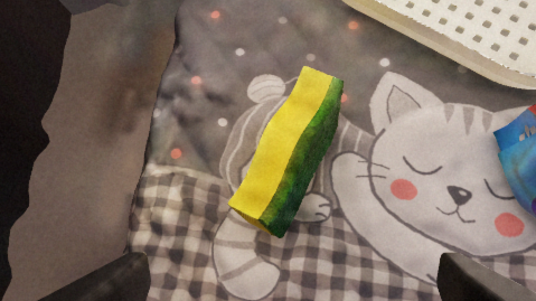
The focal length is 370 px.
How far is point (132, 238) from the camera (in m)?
0.286
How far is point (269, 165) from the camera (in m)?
0.223
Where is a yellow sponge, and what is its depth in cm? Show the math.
Pixel: (280, 148)
Opposite edges: (254, 224), (328, 75)
Size in the image = √((328 − 254)² + (224 − 75)²) = 166 px
True size ≈ 10.5 cm
Distance = focal length × true size ÷ size in the image = 370 × 10.5 ÷ 166 = 23.4 cm
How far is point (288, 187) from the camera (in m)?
0.221
